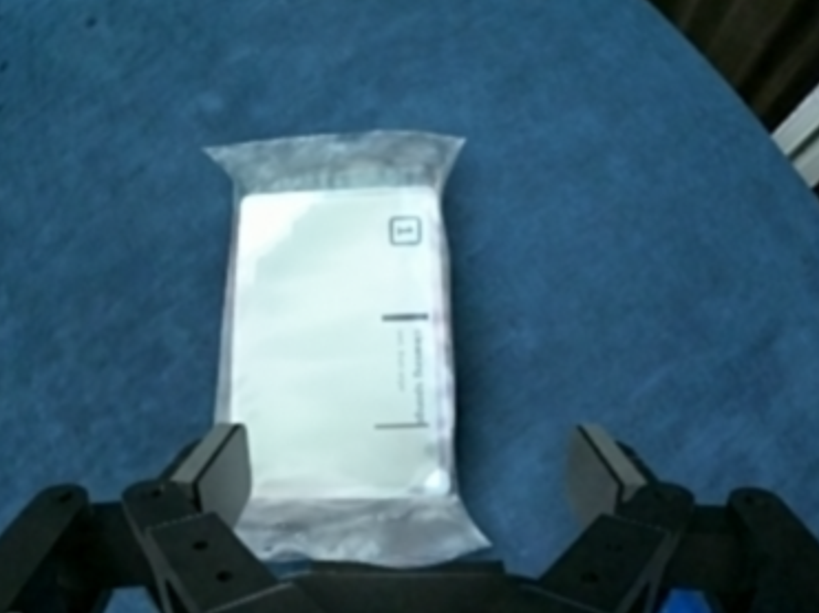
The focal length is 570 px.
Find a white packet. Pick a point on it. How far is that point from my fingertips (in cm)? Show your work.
Where the fingertips would meet: pixel (408, 451), depth ≈ 15.1 cm
White packet: pixel (352, 336), depth ≈ 17.5 cm
Forward = object depth - fingertip depth = 17.5 - 15.1 = 2.4 cm
Right of the fingertips ≈ -1.8 cm
Down from the fingertips ≈ -3.0 cm
Distance = √(forward² + right² + down²) = √(2.4² + (-1.8)² + (-3.0)²) = 4.2 cm
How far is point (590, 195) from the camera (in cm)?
22.5
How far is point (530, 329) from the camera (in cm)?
21.0
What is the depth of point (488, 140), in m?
0.231
